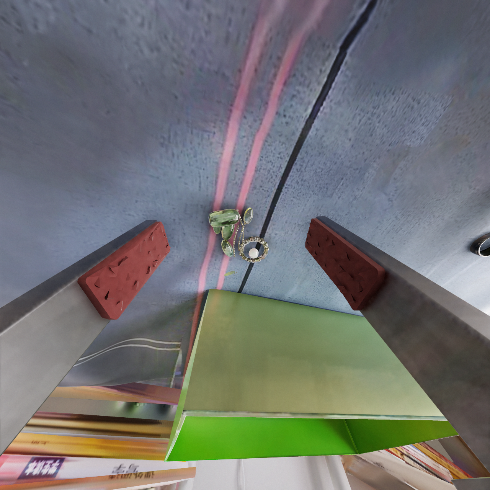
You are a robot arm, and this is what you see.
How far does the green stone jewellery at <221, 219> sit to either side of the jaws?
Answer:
left 1.0 centimeters
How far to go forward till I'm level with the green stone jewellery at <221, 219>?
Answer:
1.2 centimeters
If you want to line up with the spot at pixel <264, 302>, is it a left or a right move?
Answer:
right
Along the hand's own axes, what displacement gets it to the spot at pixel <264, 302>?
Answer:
right 2.3 centimeters, down 8.3 centimeters, forward 2.2 centimeters
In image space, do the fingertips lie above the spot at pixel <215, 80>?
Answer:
no
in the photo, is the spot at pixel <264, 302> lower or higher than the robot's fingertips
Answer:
lower
